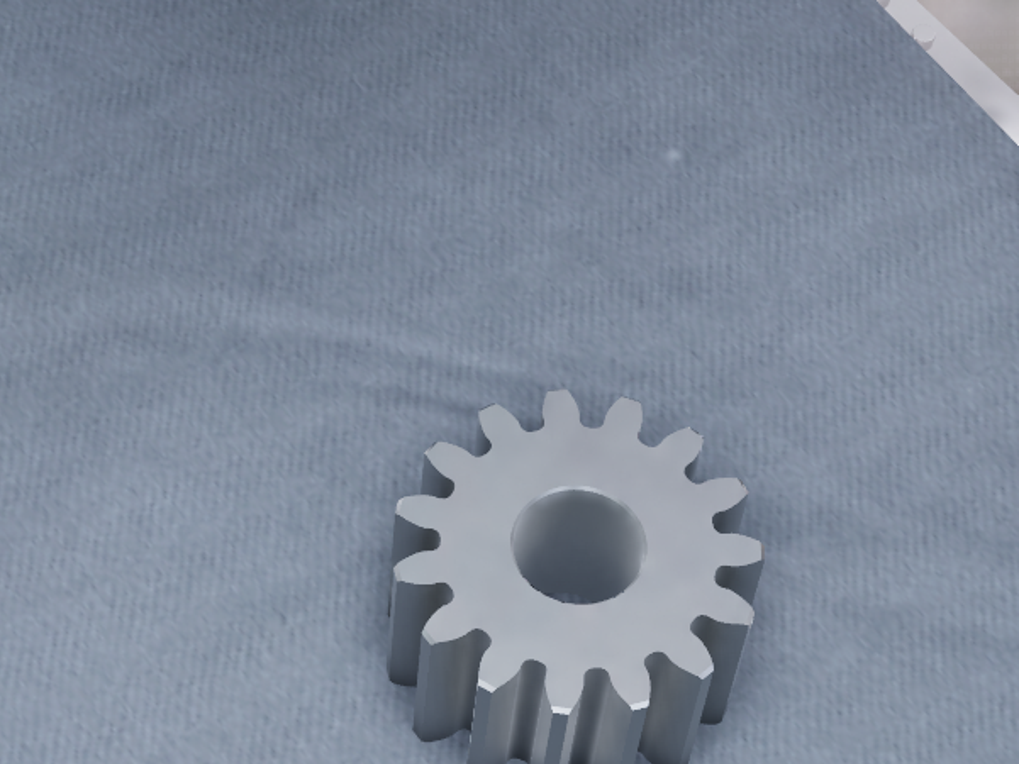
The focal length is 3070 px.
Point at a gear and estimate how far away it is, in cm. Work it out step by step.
Pixel: (531, 649)
Opposite edges: (390, 579), (752, 621)
Apparent span = √((752 - 390)² + (621 - 579)²) = 364 px
Real span ≈ 4.1 cm
Distance = focal length × real span / apparent span = 3070 × 4.1 / 364 = 34.6 cm
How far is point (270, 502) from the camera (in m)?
0.380
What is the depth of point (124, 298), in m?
0.396
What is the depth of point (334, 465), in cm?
38.3
